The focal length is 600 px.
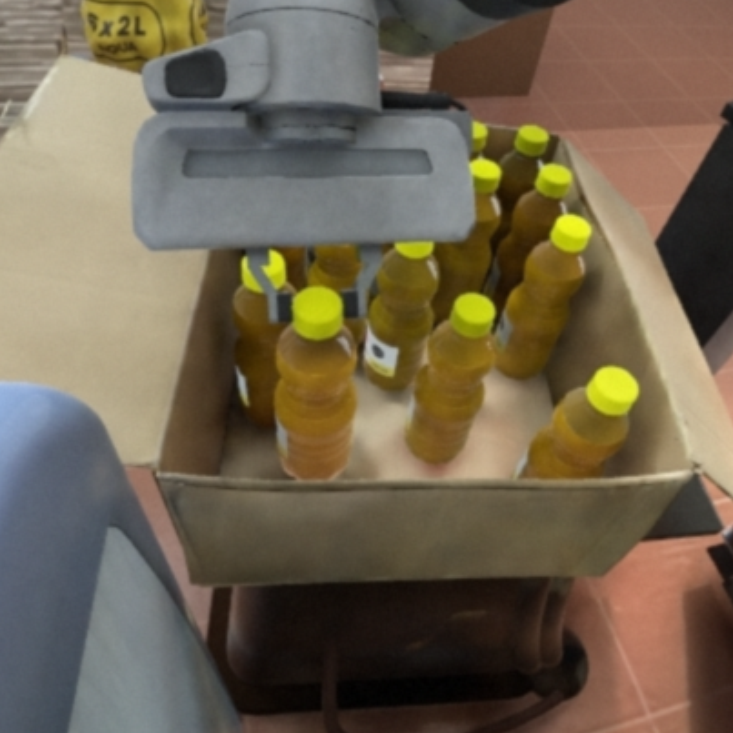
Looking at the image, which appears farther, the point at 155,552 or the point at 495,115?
the point at 495,115

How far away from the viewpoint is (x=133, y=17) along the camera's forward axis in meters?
1.00

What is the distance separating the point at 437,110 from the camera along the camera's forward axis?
36.5 centimetres

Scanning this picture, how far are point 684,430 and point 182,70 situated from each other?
381mm

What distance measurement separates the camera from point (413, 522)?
402mm

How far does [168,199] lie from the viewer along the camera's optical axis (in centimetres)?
33.8

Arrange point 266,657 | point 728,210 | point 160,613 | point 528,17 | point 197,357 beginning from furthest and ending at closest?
point 528,17 → point 266,657 → point 728,210 → point 197,357 → point 160,613

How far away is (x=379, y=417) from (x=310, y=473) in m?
0.13

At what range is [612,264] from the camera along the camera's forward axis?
0.51m

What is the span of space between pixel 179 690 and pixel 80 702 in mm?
191

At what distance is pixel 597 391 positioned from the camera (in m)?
0.41

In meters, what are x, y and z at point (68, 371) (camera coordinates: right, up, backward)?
(-0.176, -0.002, -0.373)

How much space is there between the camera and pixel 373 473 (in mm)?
572

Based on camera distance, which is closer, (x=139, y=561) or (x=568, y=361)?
(x=139, y=561)

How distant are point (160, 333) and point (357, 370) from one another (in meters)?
0.27

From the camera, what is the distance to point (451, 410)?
0.50m

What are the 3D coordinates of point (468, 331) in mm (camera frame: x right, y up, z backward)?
(76, 26, -440)
